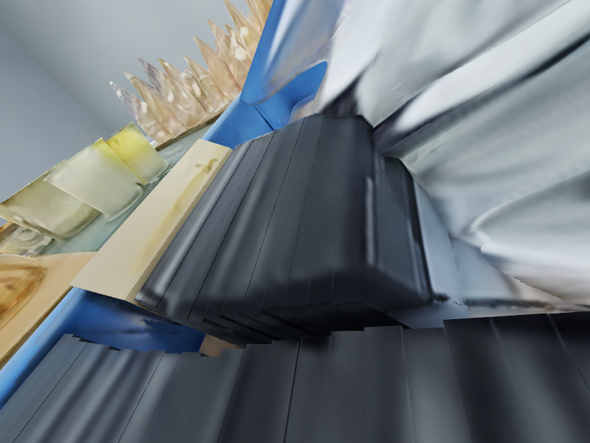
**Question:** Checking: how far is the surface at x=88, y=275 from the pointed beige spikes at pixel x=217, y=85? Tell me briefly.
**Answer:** ~54.4 centimeters

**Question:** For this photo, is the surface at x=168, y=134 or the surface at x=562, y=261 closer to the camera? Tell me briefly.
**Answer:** The surface at x=562, y=261, it seems.

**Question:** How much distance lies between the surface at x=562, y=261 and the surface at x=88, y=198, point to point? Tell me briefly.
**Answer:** roughly 46.6 centimeters

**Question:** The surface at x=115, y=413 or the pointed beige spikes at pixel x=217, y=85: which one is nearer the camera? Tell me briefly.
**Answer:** The surface at x=115, y=413 is closer.

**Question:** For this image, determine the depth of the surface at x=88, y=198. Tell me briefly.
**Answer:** Maybe 35.3 centimeters.

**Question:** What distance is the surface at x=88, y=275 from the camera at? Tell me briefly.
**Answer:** The depth is 8.2 centimeters.

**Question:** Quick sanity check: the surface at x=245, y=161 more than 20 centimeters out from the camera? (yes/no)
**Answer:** No

